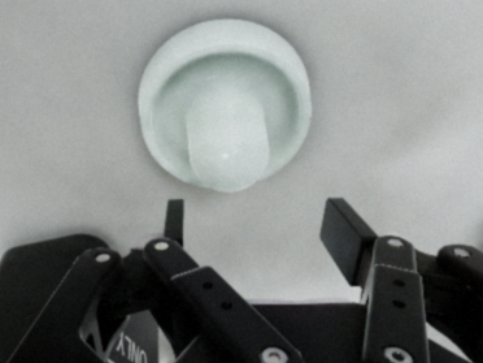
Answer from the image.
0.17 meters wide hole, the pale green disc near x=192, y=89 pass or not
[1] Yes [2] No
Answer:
[1] Yes
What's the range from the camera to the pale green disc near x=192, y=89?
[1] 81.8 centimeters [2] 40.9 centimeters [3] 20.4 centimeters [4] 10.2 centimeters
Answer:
[3] 20.4 centimeters
